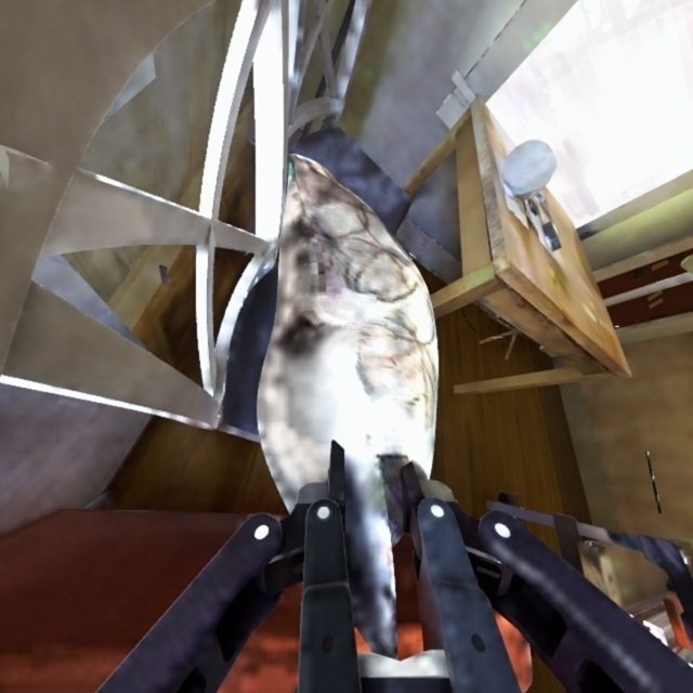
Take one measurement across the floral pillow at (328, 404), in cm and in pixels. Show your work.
Physical size ~ 12.3 cm
Edge pixels: (257, 395), (436, 418)
Size in pixels = sqrt((436 - 257)**2 + (418 - 395)**2) = 180 px
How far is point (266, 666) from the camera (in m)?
0.181
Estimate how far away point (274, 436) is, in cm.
14.4
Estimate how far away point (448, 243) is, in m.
1.533
